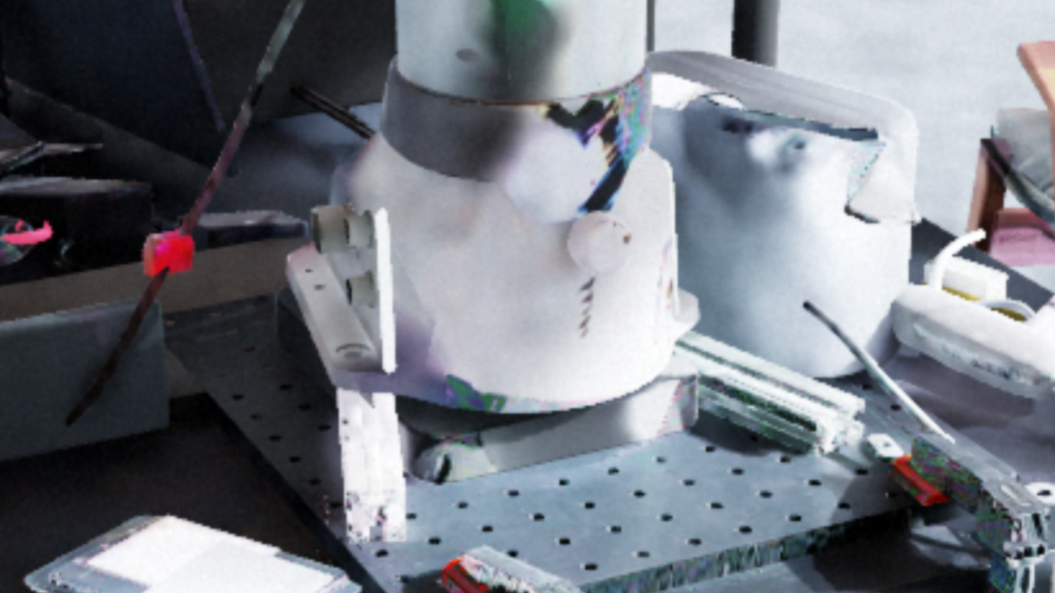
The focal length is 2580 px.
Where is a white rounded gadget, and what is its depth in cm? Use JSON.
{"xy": [1033, 368], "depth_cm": 121.7}
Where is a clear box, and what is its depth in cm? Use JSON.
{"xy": [124, 591], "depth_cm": 107.9}
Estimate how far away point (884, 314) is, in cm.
126.7
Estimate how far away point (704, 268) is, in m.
1.282
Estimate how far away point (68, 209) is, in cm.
146.7
